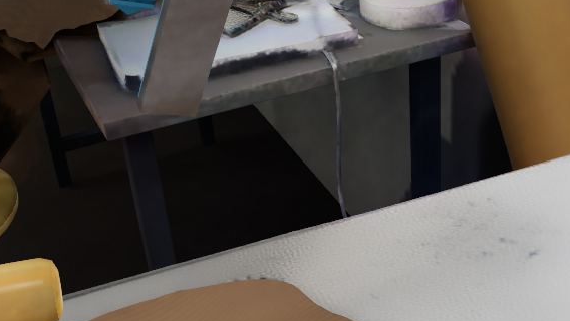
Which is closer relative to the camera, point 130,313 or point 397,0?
point 130,313

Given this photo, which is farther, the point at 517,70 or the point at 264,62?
the point at 264,62

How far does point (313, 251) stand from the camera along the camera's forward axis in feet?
1.85

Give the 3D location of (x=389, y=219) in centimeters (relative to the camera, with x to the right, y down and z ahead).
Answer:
(7.1, 4.0, 58.6)

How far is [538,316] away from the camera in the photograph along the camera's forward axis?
19.32 inches

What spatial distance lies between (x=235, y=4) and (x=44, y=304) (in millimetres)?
727

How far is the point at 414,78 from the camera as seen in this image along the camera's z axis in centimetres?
112.1

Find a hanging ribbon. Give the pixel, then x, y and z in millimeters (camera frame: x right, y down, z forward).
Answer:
[334, 68], at (55, -102, 958)

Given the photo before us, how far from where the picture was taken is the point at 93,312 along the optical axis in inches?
20.87

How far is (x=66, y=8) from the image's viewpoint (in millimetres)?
1100

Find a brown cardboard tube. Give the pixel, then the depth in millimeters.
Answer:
(553,22), 904 millimeters

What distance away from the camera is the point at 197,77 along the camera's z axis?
1.094ft

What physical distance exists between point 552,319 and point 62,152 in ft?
5.87

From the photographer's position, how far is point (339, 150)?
1.00m

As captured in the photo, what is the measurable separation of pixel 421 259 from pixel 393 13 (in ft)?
1.79

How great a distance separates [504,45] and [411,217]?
404 millimetres

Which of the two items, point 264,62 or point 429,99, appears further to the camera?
point 429,99

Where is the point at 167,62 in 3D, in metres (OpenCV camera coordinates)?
(-0.044, -0.036, 0.325)

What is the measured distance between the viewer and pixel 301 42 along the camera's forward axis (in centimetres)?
98.3
